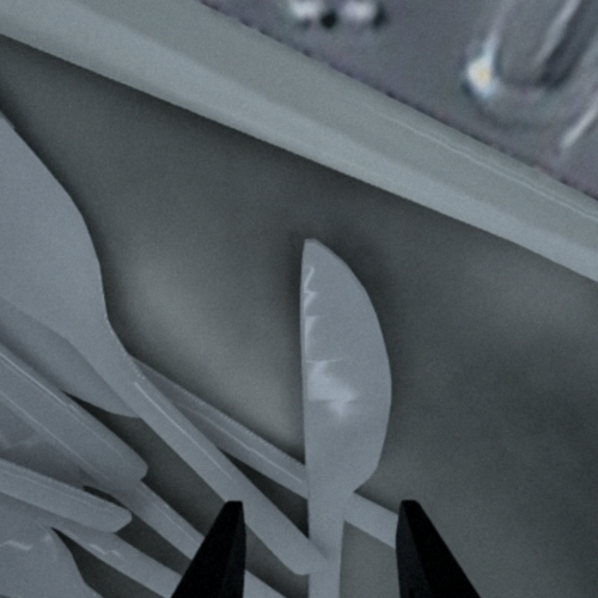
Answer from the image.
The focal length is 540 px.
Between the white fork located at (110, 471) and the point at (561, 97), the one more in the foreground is the point at (561, 97).
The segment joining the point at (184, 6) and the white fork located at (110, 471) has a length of 4.1 inches.
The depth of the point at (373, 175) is 3.1 inches.
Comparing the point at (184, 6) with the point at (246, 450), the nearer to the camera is the point at (184, 6).
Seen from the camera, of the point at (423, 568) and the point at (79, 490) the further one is the point at (79, 490).
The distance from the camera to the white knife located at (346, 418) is 4.8 inches.
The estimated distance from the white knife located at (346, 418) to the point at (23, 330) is 2.8 inches.
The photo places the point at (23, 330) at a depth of 4.4 inches.
